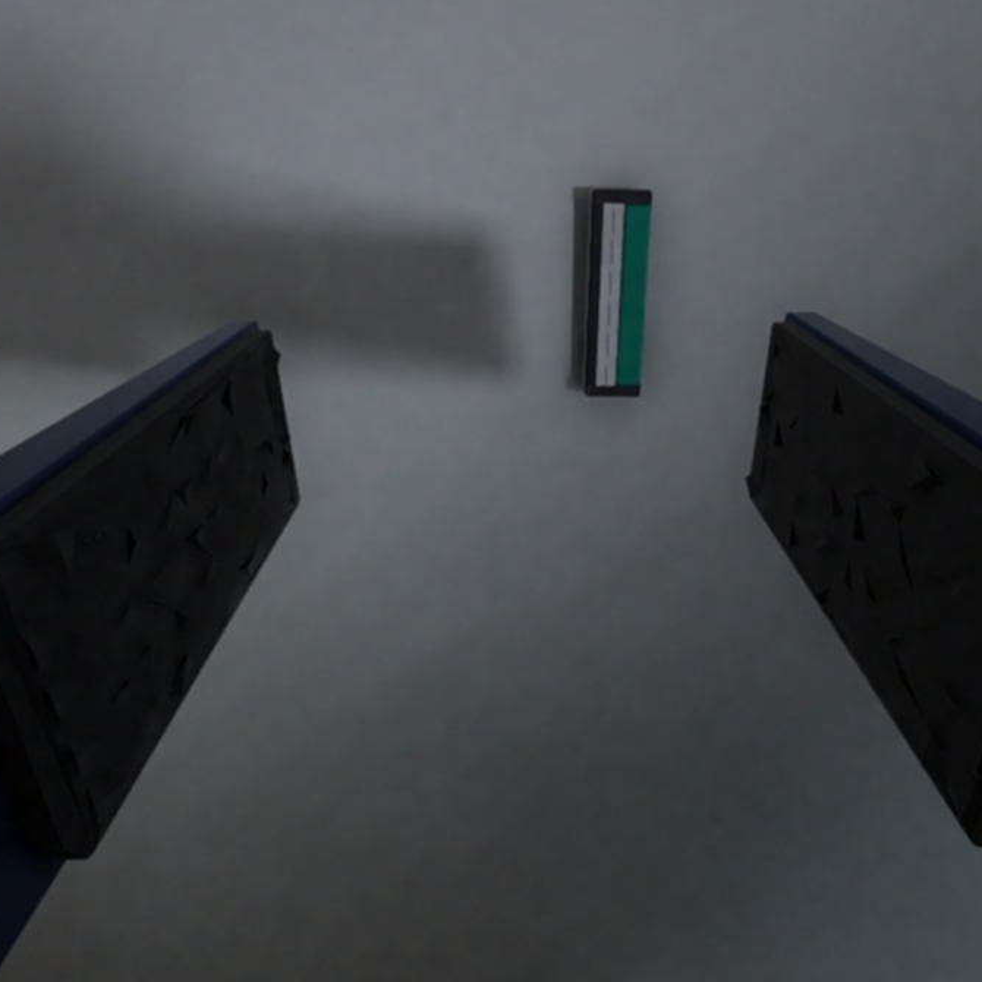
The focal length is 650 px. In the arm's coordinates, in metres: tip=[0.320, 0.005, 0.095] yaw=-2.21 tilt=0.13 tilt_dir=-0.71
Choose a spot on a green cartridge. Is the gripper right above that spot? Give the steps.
Green cartridge: pixel (620, 295)
Going straight down, the gripper lands at: (519, 357)
Gap right in the picture ≈ 0.019 m
Gap up in the picture ≈ 0.012 m
Picture right, in the arm's axes = (cos(yaw), sin(yaw)) = (cos(-2.21), sin(-2.21)) = (-0.597, -0.803)
Picture up, in the arm's axes = (-sin(yaw), cos(yaw)) = (0.803, -0.597)
Move = gap right · picture right + gap up · picture up = 0.019 · (-0.597, -0.803) + 0.012 · (0.803, -0.597) = (-0.002, -0.022) m
New position = tip + move = (0.320, 0.005) + (-0.002, -0.022) = (0.318, -0.017) m
Distance to move = √((-0.002)² + (-0.022)²) = 0.022 m
Lined up (within 0.02 m)? 0.022 ≥ 0.02, so no
